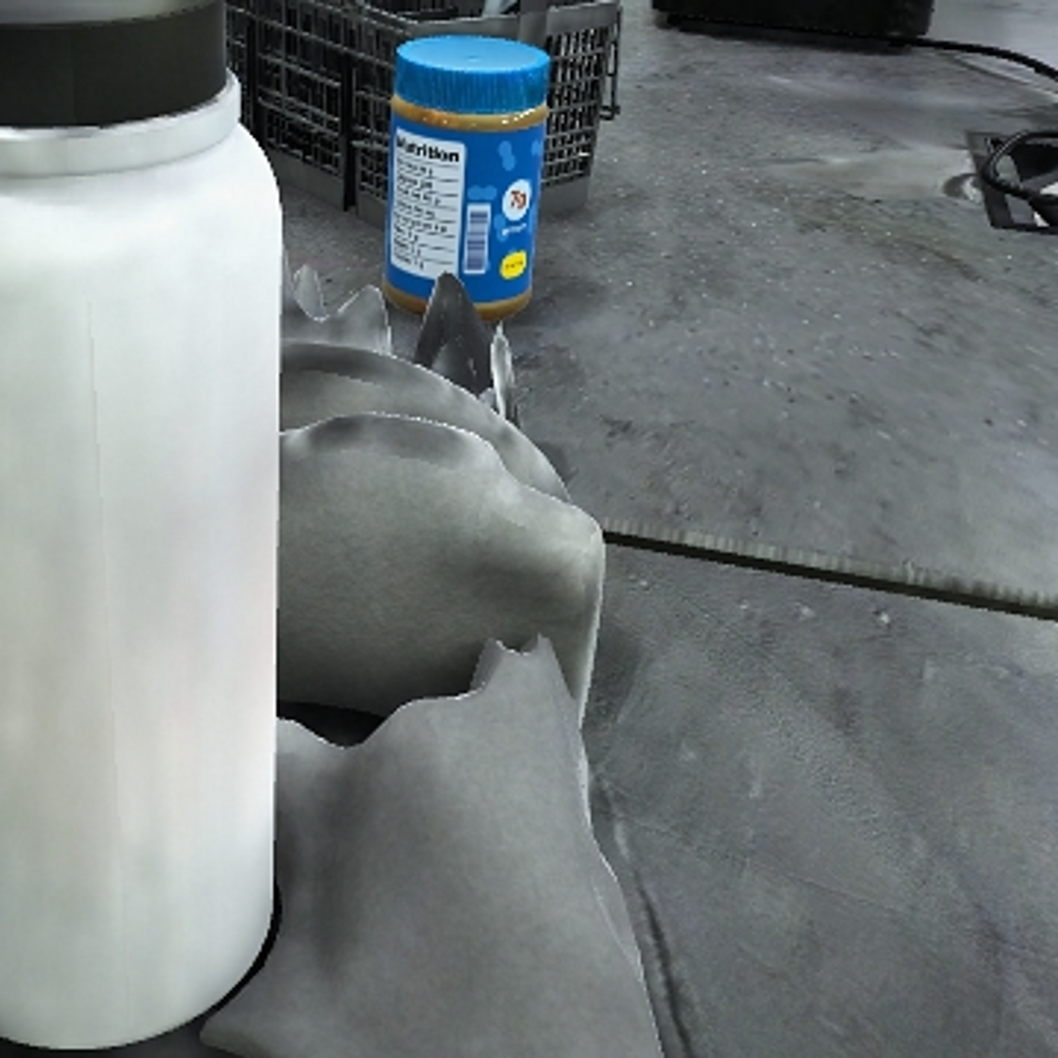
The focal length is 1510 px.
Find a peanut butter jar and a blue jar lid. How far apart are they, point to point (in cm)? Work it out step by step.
Peanut butter jar: at (442, 174), depth: about 70.3 cm
Blue jar lid: at (427, 66), depth: about 68.5 cm
Offset in the image plane: about 4.6 cm
Depth offset = 70.3 - 68.5 = 1.8 cm
Straight-line distance = sqrt(offset in the image plane^2 + depth offset^2) = sqrt(4.6^2 + 1.8^2) = 4.9 cm
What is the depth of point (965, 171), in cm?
100.7
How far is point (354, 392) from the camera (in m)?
0.480
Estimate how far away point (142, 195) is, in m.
0.261
